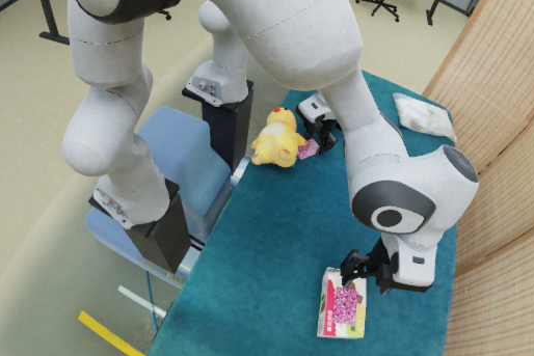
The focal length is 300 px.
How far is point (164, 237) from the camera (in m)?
0.819
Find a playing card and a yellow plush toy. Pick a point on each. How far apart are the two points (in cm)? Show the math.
Playing card: pixel (340, 310), depth ≈ 63.2 cm
Yellow plush toy: pixel (282, 130), depth ≈ 84.4 cm
Offset across the image ≈ 45.1 cm
Depth offset = 84.4 - 63.2 = 21.2 cm
Total distance = sqrt(offset across the image^2 + depth offset^2) = sqrt(45.1^2 + 21.2^2) = 49.8 cm
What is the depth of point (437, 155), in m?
0.343
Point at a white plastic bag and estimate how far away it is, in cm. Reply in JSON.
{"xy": [420, 112], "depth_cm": 109.4}
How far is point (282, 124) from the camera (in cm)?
87.3
